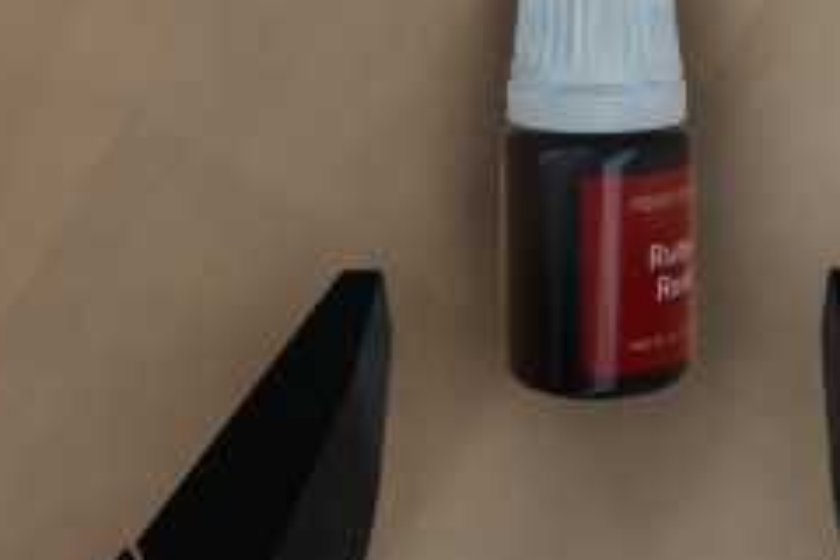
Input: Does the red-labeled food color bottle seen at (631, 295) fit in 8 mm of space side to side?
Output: Nope
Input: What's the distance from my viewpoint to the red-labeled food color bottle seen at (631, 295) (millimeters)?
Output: Approx. 130 mm
